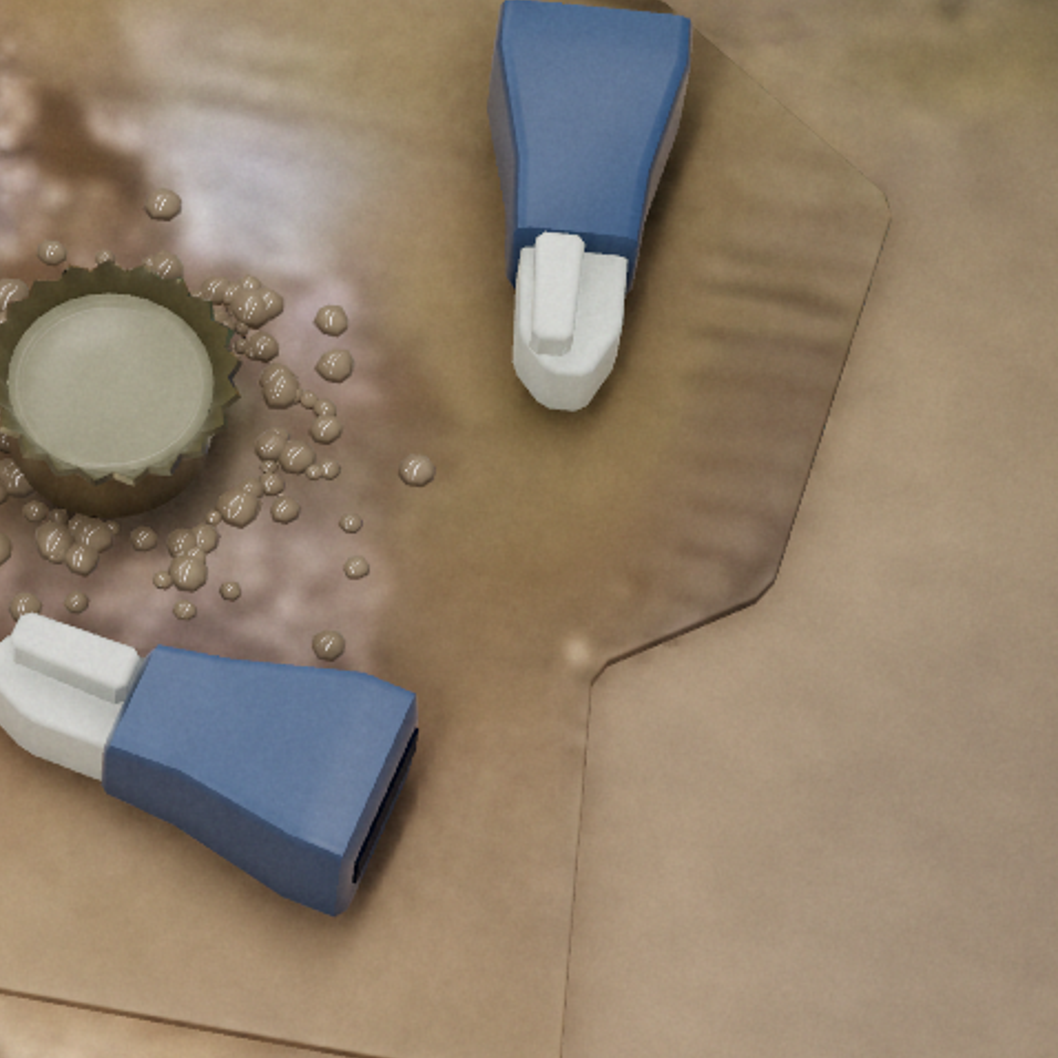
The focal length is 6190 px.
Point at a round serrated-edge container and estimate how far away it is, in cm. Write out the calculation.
Pixel: (83, 406)
Endpoints: (62, 274), (173, 497)
Size in the image = sqrt((173 - 62)^2 + (497 - 274)^2) = 249 px
Actual size: about 3.0 cm
Distance from the camera = focal length * actual size / size in the image = 6190 * 3.0 / 249 = 74.6 cm
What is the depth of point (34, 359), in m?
0.747
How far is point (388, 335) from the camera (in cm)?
76.2
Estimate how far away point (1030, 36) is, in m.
0.786
